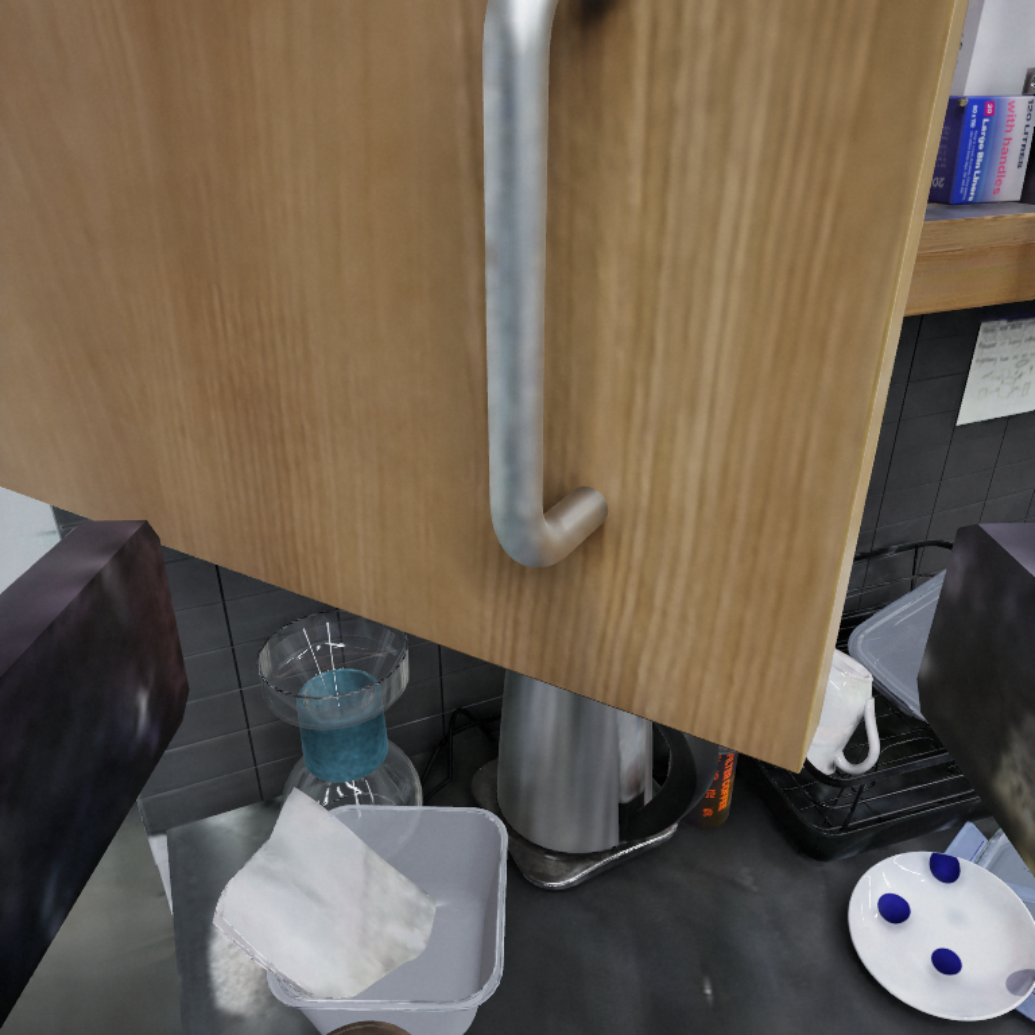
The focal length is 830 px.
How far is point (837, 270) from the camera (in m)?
0.134
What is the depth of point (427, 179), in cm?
16.6
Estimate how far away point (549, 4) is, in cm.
11.2
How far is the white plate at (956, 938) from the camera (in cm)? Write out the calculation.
True size ≈ 13.6 cm
Opposite edges: (941, 853), (941, 1017)
Size in pixels = 1017 − 853 = 164 px
Distance from the camera = focal length × true size ÷ size in pixels = 830 × 13.6 ÷ 164 = 68.8 cm
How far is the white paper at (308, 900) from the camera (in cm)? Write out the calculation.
True size ≈ 13.7 cm
Opposite edges: (253, 855), (393, 970)
Size in pixels = √((393 − 253)² + (970 − 855)²) = 181 px
Distance from the camera = focal length × true size ÷ size in pixels = 830 × 13.7 ÷ 181 = 62.8 cm
